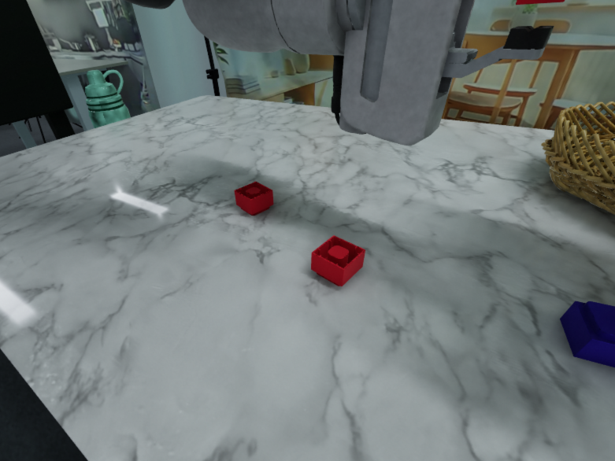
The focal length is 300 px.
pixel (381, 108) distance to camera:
24.1 cm
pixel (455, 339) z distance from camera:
21.1 cm
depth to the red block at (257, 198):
32.2 cm
